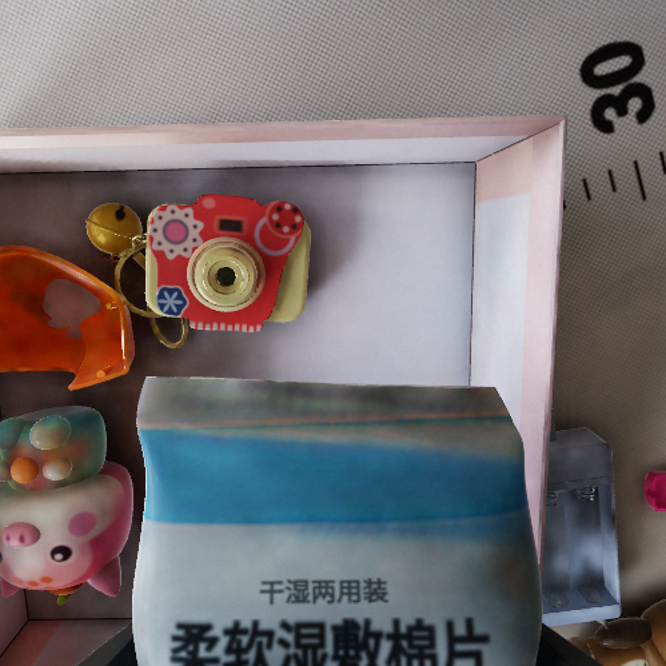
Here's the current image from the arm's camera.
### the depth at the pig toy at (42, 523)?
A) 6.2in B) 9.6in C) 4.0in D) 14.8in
A

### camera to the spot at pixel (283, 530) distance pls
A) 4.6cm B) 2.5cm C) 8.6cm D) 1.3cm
C

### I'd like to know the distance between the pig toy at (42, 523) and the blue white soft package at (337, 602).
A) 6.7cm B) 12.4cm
B

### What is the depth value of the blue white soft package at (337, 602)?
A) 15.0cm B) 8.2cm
B

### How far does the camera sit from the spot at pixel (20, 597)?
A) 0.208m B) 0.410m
A

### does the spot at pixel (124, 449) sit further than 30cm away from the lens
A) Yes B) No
B

